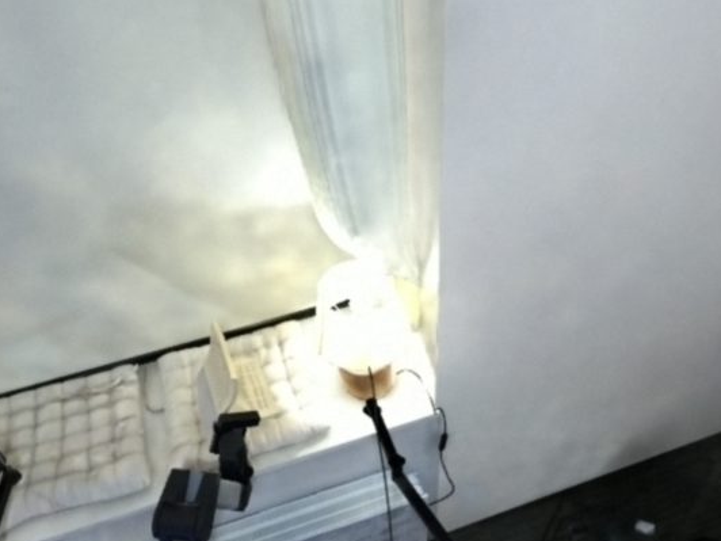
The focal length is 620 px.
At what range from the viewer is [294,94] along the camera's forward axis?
120.8cm

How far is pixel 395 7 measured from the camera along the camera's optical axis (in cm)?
110.3

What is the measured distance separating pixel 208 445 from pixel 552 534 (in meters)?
1.299

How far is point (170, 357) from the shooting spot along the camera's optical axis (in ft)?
5.903

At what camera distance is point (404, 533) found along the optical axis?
1.809 meters

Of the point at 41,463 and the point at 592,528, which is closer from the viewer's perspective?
the point at 41,463

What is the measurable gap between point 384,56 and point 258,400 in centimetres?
91.3

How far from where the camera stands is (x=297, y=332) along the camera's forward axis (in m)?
1.855

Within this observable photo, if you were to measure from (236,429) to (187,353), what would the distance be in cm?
48.9

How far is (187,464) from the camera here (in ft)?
5.042

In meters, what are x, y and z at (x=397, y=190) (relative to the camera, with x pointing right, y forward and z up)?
(0.078, 1.335, 0.170)

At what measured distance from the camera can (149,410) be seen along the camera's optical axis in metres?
1.728

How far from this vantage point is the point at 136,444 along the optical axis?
158.7cm

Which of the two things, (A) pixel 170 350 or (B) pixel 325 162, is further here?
(A) pixel 170 350

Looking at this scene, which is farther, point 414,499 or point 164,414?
point 164,414

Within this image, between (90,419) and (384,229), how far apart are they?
970mm

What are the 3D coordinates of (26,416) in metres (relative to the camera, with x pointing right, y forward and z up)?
(-0.913, 1.667, -0.400)
